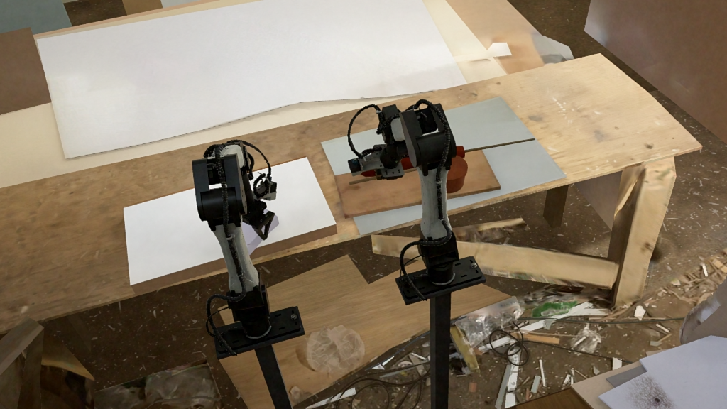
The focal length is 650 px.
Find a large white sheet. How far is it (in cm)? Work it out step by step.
Location: (121, 97)
Edge pixels: (51, 99), (437, 27)
Size in pixels = √((437 − 51)² + (99 − 27)²) = 393 px
Real size ≈ 157.2 cm
Distance from the camera = focal length × real size / size in pixels = 650 × 157.2 / 393 = 260.0 cm
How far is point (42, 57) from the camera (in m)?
2.77
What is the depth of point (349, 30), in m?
2.73
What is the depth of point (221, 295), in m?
1.41
